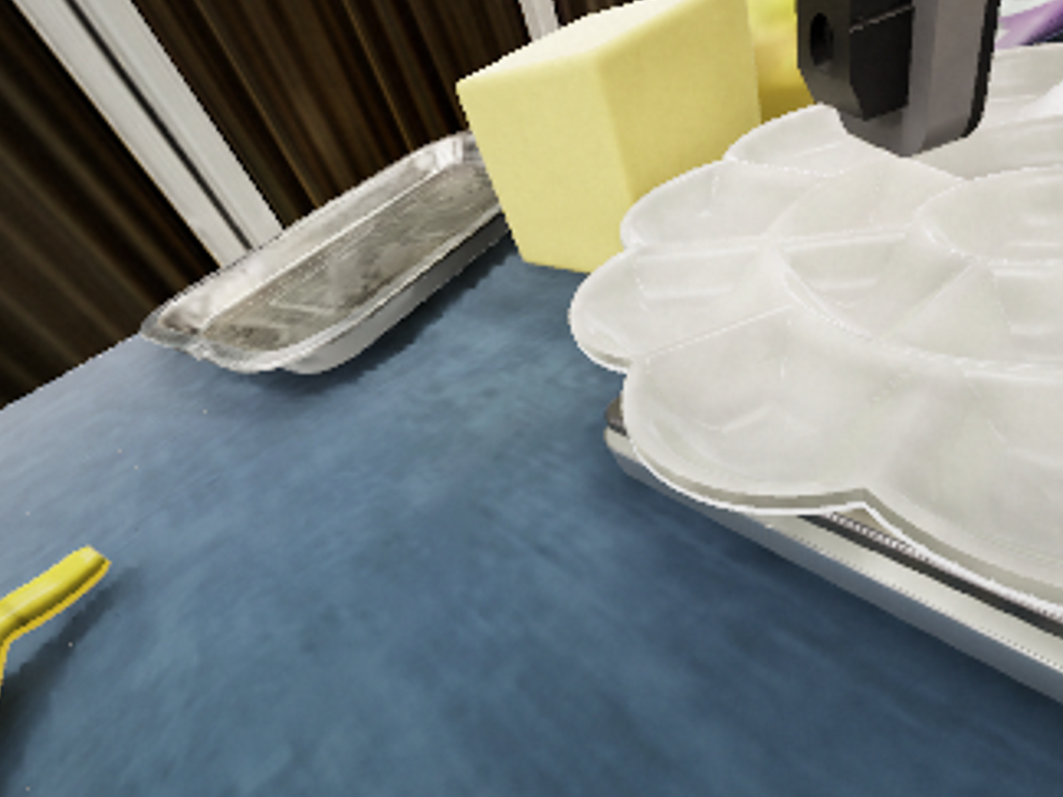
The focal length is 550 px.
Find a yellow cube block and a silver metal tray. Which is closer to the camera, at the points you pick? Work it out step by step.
Yellow cube block: pixel (572, 116), depth ≈ 15.8 cm
Silver metal tray: pixel (451, 214), depth ≈ 30.9 cm
Depths: 15.8 < 30.9
Closer to the camera: yellow cube block
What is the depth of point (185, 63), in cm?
39.2
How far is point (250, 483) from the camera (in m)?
0.170
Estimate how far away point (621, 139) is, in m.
0.154
